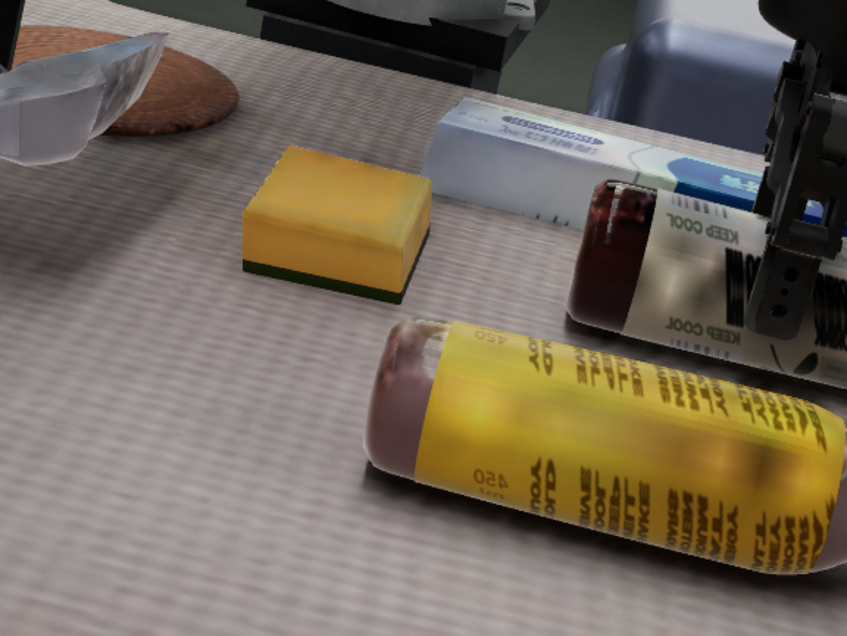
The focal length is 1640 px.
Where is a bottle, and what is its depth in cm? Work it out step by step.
Location: (787, 518)
Endpoints: (631, 540), (673, 369)
Apparent size = √((673 − 631)² + (540 − 369)²) = 176 px
True size ≈ 5.8 cm
Distance = focal length × true size / apparent size = 1640 × 5.8 / 176 = 54.0 cm
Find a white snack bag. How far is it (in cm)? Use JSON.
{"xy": [102, 81], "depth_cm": 60.3}
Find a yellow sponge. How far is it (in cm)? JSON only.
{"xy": [372, 256], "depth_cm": 67.4}
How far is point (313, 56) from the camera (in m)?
0.982
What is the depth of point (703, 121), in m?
1.143
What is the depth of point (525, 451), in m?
0.525
